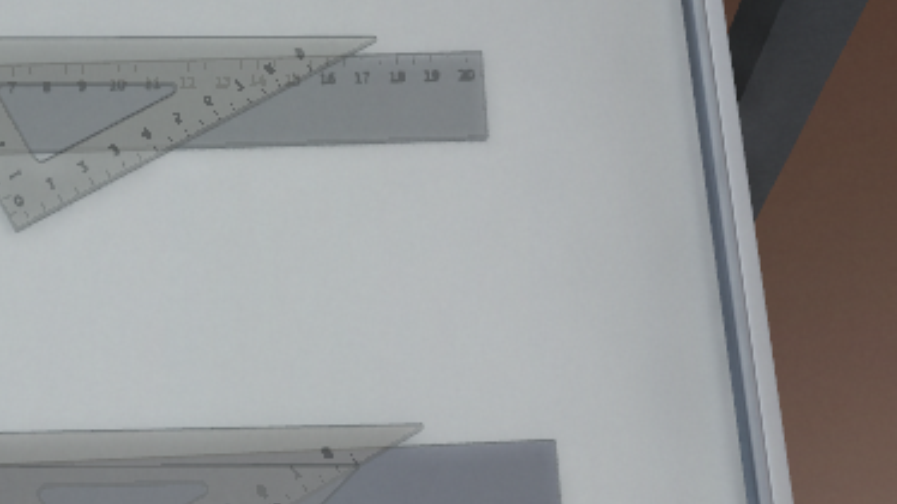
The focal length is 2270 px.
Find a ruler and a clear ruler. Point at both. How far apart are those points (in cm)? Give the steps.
Ruler: pixel (514, 476), depth ≈ 60.2 cm
Clear ruler: pixel (300, 111), depth ≈ 64.6 cm
Gap across the image ≈ 11.1 cm
Depth gap = 64.6 - 60.2 = 4.4 cm
Total distance = sqrt(gap across the image^2 + depth gap^2) = sqrt(11.1^2 + 4.4^2) = 11.9 cm
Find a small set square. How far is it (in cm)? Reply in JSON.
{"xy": [37, 495], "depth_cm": 59.1}
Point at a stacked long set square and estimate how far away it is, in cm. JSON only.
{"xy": [73, 450], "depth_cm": 59.8}
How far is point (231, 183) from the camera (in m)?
0.638
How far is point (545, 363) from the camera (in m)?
0.618
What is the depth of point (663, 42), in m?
0.663
